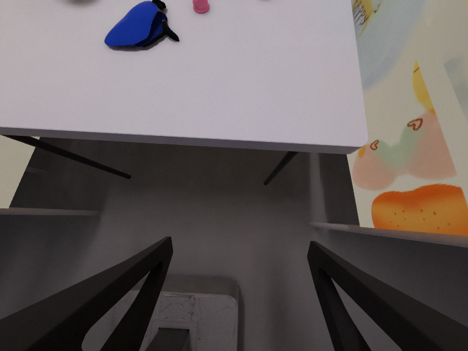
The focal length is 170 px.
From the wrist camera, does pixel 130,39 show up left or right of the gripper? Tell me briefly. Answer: Left, no doubt.
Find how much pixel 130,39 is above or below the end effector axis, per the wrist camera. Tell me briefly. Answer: About 22 cm up.
